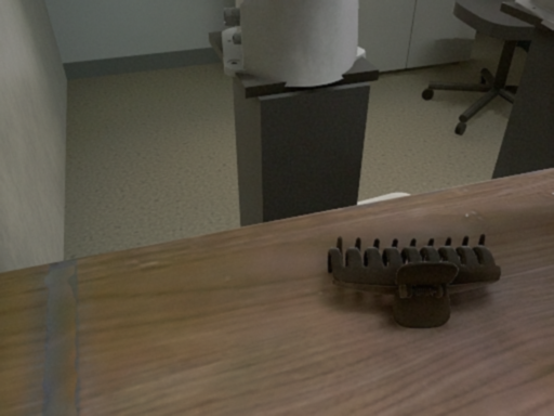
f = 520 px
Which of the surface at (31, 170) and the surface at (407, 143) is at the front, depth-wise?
The surface at (31, 170).
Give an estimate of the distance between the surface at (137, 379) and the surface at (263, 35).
approx 42.6 cm
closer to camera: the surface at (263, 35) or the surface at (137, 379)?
The nearer one is the surface at (137, 379).
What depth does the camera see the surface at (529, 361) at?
About 30.9 cm.
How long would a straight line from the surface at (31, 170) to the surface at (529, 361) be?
roughly 144.6 cm
